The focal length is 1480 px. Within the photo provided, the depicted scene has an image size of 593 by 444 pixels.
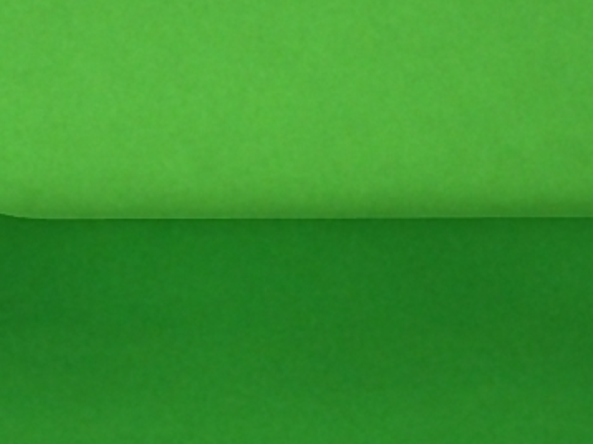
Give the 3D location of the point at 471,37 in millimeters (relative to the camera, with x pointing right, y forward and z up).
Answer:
(12, 101, 13)

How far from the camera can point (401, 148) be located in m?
0.105

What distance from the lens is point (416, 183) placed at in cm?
10.6

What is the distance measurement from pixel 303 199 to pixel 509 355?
0.022 m

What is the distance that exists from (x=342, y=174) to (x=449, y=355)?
0.020 m

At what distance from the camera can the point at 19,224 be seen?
0.351 ft

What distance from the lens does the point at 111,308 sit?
0.315ft

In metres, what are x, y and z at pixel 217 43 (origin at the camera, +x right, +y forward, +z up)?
(-0.005, 0.101, 0.012)

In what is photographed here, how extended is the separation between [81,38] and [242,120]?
12mm

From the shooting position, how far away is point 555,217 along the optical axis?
4.20 inches

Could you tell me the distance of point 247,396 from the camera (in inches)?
3.50

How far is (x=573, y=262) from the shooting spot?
0.101 metres

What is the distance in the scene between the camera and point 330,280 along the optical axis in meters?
0.099

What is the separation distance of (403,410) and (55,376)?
2.1 centimetres

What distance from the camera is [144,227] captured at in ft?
0.349

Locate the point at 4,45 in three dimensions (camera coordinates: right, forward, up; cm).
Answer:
(-2.0, 10.2, 1.2)
